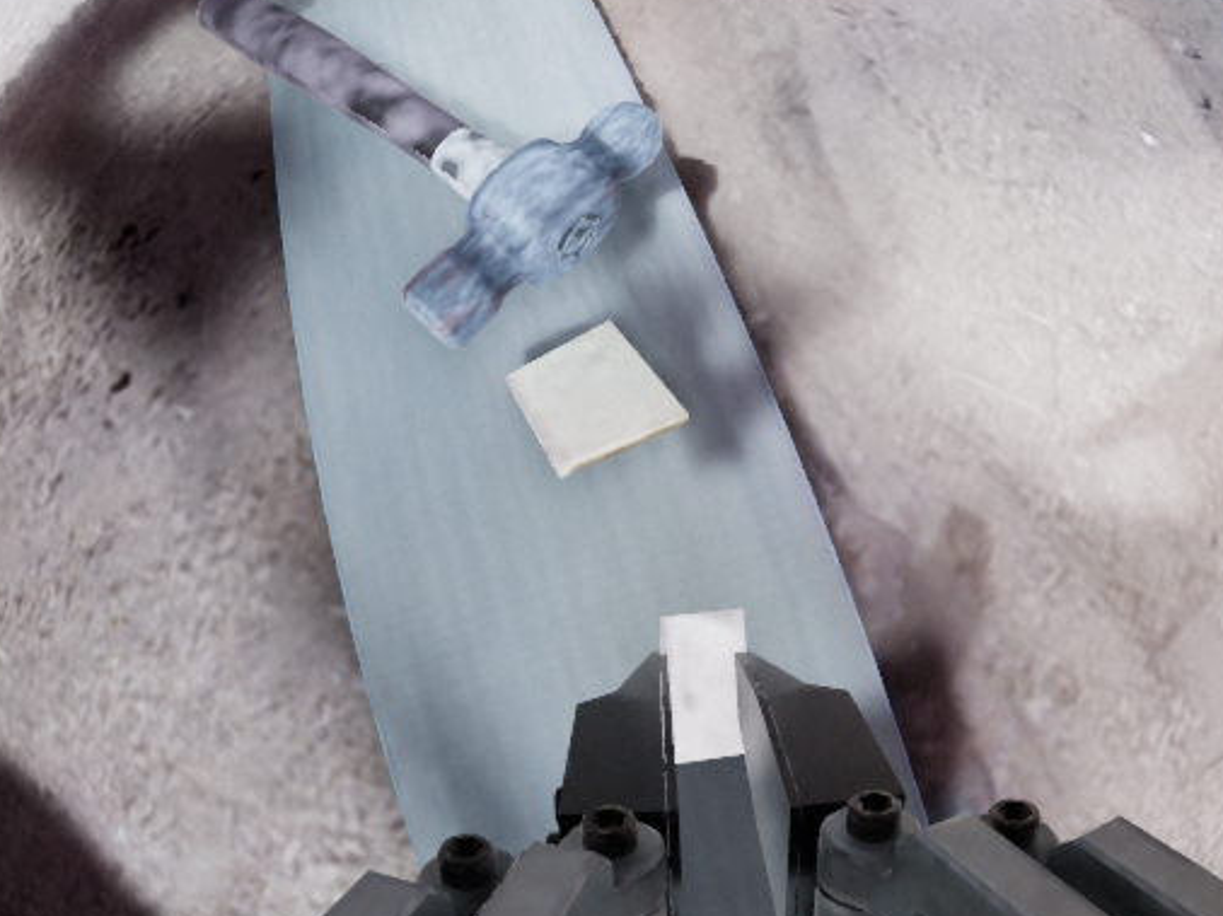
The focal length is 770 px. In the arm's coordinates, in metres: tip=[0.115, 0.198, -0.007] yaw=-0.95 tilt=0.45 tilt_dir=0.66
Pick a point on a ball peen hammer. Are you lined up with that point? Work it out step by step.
Ball peen hammer: pixel (530, 230)
Going straight down, the gripper lands at: (690, 671)
Offset right in the picture: about -0.037 m
Offset up in the picture: about 0.116 m
Picture right, in the arm's axes = (cos(yaw), sin(yaw)) = (cos(-0.95), sin(-0.95)) = (0.582, -0.813)
Picture up, in the arm's axes = (-sin(yaw), cos(yaw)) = (0.813, 0.582)
Move = offset right * picture right + offset up * picture up = -0.037 * (0.582, -0.813) + 0.116 * (0.813, 0.582) = (0.073, 0.098) m
Goal = tip + move = (0.115, 0.198) + (0.073, 0.098) = (0.188, 0.296) m
Distance to move = sqrt(0.073^2 + 0.098^2) = 0.122 m
Lined up (within 0.02 m)? 0.122 >= 0.02, so no
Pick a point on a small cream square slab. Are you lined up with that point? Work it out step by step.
Small cream square slab: pixel (574, 402)
Going straight down, the gripper lands at: (690, 671)
Offset right in the picture: about -0.027 m
Offset up in the picture: about 0.070 m
Picture right, in the arm's axes = (cos(yaw), sin(yaw)) = (cos(-0.95), sin(-0.95)) = (0.582, -0.813)
Picture up, in the arm's axes = (-sin(yaw), cos(yaw)) = (0.813, 0.582)
Move = offset right * picture right + offset up * picture up = -0.027 * (0.582, -0.813) + 0.070 * (0.813, 0.582) = (0.041, 0.063) m
Goal = tip + move = (0.115, 0.198) + (0.041, 0.063) = (0.156, 0.261) m
Distance to move = sqrt(0.041^2 + 0.063^2) = 0.075 m
Lined up (within 0.02 m)? 0.075 >= 0.02, so no
